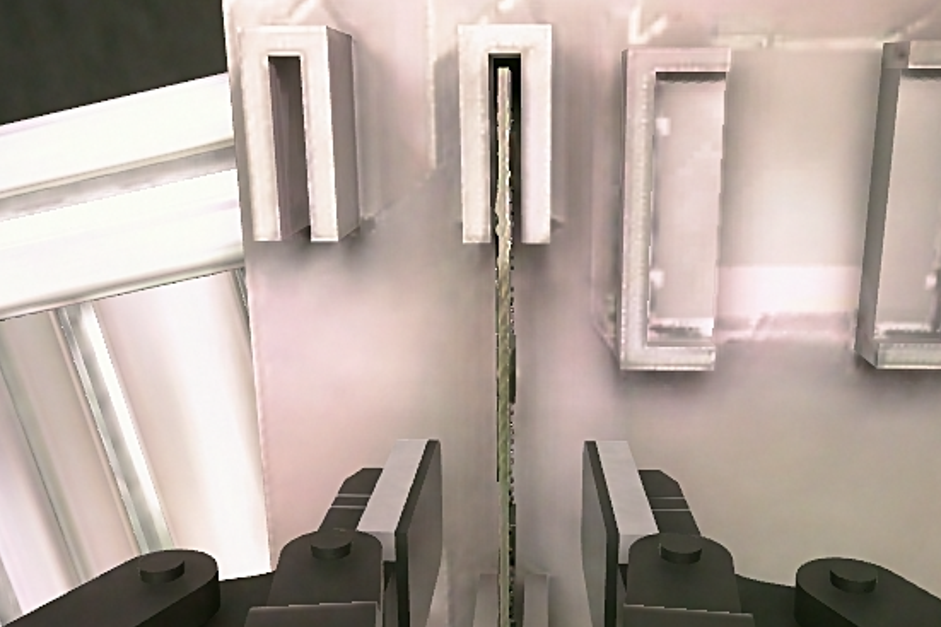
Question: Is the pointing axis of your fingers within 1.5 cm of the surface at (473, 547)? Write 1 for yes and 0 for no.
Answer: 0

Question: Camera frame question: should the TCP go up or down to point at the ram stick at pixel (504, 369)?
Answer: up

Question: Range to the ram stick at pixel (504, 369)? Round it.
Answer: 16 cm

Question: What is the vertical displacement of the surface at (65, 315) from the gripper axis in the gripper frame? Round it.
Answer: up: 2 cm

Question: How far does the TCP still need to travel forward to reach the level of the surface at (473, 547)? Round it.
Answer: 5 cm

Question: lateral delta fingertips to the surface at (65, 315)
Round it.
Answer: left: 10 cm

